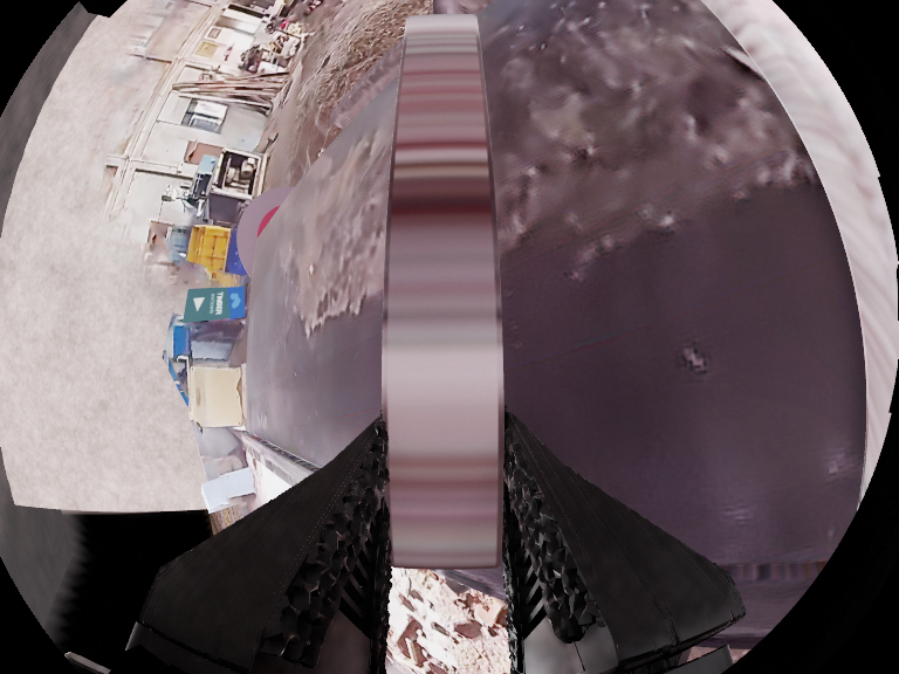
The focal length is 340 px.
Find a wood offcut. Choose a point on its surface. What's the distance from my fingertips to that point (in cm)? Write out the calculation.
Where the fingertips would meet: at (447, 426), depth ≈ 9.9 cm
Wood offcut: at (434, 522), depth ≈ 7.7 cm
Forward = object depth - fingertip depth = 7.7 - 9.9 = -2.2 cm
Right of the fingertips ≈ -0.3 cm
Down from the fingertips ≈ 2.0 cm
Total distance = √(forward² + right² + down²) = √((-2.2)² + (-0.3)² + 2.0²) = 3.0 cm
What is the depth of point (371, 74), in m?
0.438
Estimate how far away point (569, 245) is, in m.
0.108
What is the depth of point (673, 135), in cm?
8.0
